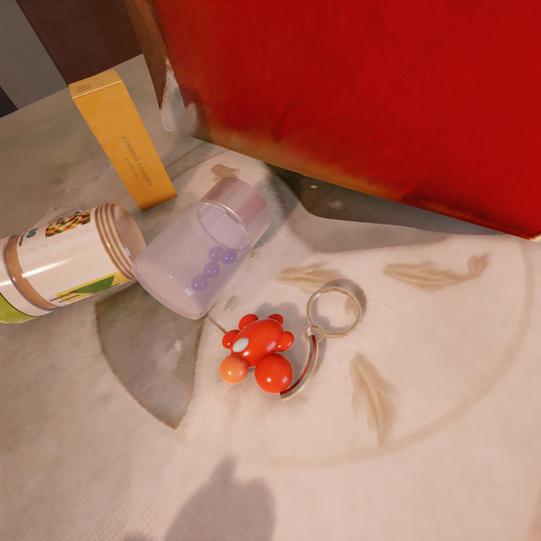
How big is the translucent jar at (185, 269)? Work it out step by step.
Actual size ≈ 5.7 cm
Opposite edges: (156, 299), (237, 219)
Size in pixels = √((237 - 156)² + (299 - 219)²) = 114 px
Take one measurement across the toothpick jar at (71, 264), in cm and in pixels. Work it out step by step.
Actual size ≈ 4.1 cm
Opposite edges: (56, 220), (83, 298)
Size in pixels = √((83 - 56)² + (298 - 220)²) = 83 px
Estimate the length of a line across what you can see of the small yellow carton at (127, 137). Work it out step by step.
Actual size ≈ 2.8 cm
Opposite edges: (103, 150), (145, 129)
Size in pixels = √((145 - 103)² + (150 - 129)²) = 47 px
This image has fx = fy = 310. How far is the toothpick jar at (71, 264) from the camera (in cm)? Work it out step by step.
Distance = focal length · actual size / size in pixels = 310 · 4.1 / 83 = 15.3 cm
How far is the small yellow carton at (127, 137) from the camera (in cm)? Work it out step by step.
Distance = focal length · actual size / size in pixels = 310 · 2.8 / 47 = 18.5 cm
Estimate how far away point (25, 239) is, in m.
0.150
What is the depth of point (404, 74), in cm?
13.8
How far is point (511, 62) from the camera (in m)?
0.114
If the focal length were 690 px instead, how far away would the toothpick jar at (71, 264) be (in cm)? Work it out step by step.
Distance = focal length · actual size / size in pixels = 690 · 4.1 / 83 = 34.1 cm
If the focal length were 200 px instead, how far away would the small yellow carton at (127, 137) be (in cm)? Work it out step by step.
Distance = focal length · actual size / size in pixels = 200 · 2.8 / 47 = 11.9 cm
